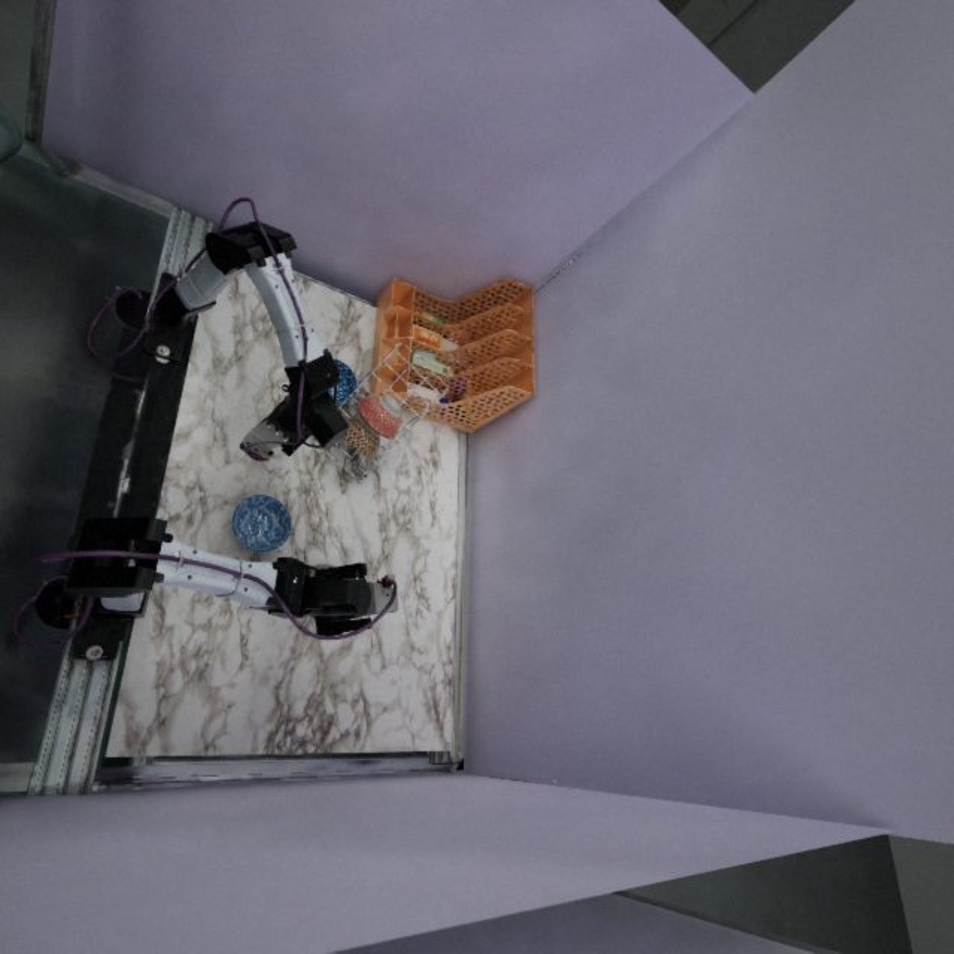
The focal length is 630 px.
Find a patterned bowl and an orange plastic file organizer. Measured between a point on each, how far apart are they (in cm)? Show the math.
Patterned bowl: pixel (261, 528), depth ~ 132.5 cm
Orange plastic file organizer: pixel (513, 383), depth ~ 163.9 cm
Difference in the image plane ~ 65.6 cm
Depth difference = 163.9 - 132.5 = 31.4 cm
Total distance = sqrt(difference in the image plane**2 + depth difference**2) = sqrt(65.6**2 + 31.4**2) = 72.7 cm
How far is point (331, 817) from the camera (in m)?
0.821
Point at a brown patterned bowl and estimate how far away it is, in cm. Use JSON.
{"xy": [370, 438], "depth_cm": 140.2}
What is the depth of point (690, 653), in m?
1.036
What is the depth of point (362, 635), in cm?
140.2
